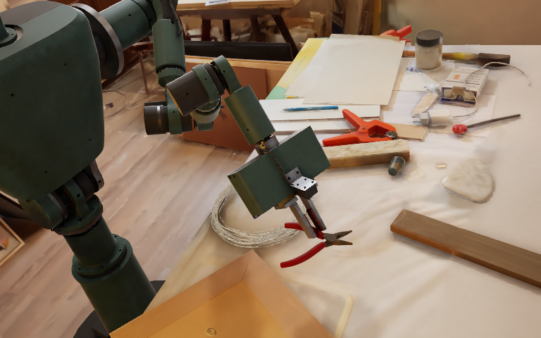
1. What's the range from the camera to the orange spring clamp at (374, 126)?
1.047 metres.
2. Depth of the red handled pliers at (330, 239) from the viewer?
0.745 metres.
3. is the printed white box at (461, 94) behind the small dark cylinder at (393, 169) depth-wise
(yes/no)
Yes.
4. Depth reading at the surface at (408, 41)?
1.344 metres.
